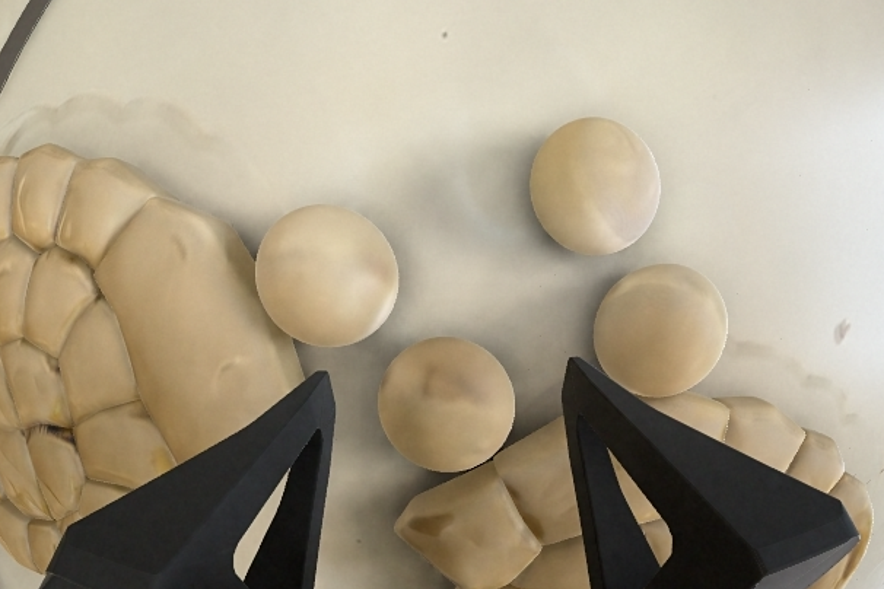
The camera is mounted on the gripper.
Tell me how far into the scene the grey blade sits, measured from the camera. In mm, please. 177 mm.
How far forward must the end effector still travel before its fingertips draw even with the dough portion located at (133,445), in mm? 9 mm.
what's the forward distance to the surface at (67,423) from the fingertips along the gripper's pointing direction
In mm, please. 11 mm.
